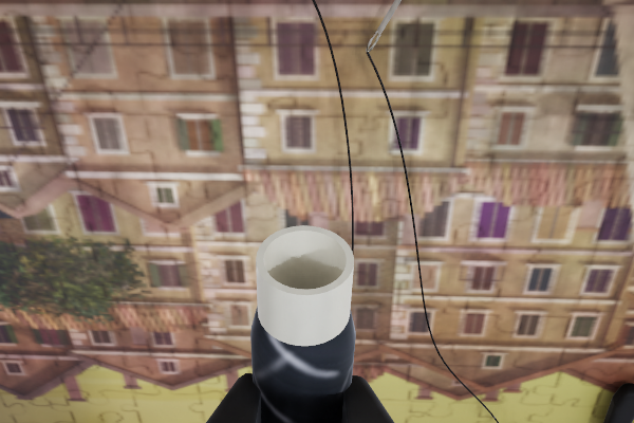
**Question:** Is the silver sewing needle at x=392, y=12 left or right of the robot hand?
**Answer:** right

**Question:** Measure how far the silver sewing needle at x=392, y=12 sits above or below the gripper's centerline in the wrist view. I need it in centimetres. Digits only. Positive means up.
**Answer:** 4.6

**Question:** if the hand moves 3 cm straight ahead, does it still fall short of the silver sewing needle at x=392, y=12
**Answer:** yes

